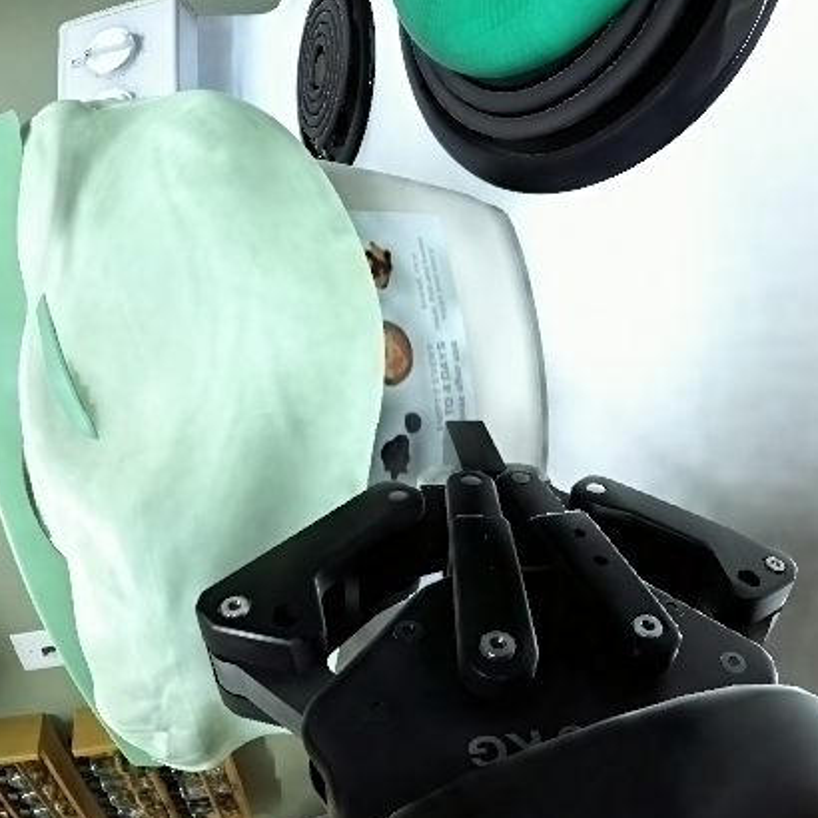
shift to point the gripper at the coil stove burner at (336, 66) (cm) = left 5.0 and up 18.4
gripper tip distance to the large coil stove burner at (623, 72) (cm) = 13.5
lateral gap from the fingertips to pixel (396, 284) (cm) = left 2.1
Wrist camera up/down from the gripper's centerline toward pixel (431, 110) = up
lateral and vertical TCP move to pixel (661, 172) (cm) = right 6.2 and up 9.4
